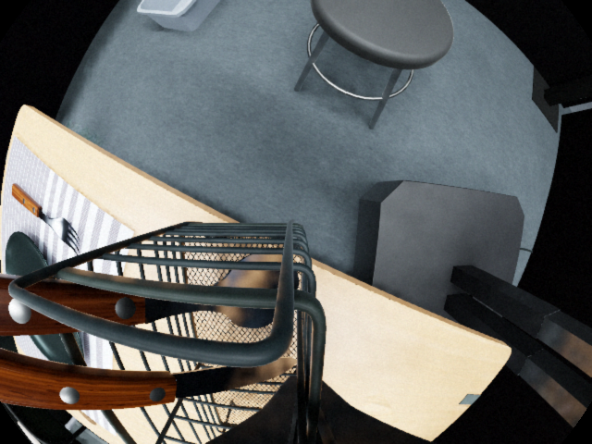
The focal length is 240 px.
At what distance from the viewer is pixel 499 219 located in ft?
1.881

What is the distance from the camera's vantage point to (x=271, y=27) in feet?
2.359

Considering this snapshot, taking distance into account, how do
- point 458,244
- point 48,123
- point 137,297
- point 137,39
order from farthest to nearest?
point 137,39 → point 458,244 → point 48,123 → point 137,297

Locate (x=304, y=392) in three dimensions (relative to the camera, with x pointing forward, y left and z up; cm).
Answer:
(6.8, -0.3, -5.9)

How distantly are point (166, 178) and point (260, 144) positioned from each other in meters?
0.382

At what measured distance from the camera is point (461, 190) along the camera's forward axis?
562 millimetres

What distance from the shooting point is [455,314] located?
545 millimetres

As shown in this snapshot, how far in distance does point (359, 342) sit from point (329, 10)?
0.540m

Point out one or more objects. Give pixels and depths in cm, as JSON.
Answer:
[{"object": "brown handled utensil", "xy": [103, 388], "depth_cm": 4.5}, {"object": "stool", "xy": [388, 31], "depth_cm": 33.8}, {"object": "black wire utensil basket", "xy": [217, 297], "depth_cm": 4.0}, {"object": "fork", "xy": [64, 225], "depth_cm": 16.6}]

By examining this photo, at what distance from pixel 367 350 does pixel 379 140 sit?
759 millimetres

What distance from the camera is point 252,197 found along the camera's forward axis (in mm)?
810

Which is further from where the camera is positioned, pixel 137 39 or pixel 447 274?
pixel 137 39

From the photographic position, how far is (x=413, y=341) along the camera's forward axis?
0.614 feet

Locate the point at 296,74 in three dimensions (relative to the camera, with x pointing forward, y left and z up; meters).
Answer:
(0.750, -0.002, 0.534)

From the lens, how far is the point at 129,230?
6.66 inches

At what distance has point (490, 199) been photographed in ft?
1.853

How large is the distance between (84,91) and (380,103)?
1.356 metres

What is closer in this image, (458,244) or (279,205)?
(458,244)
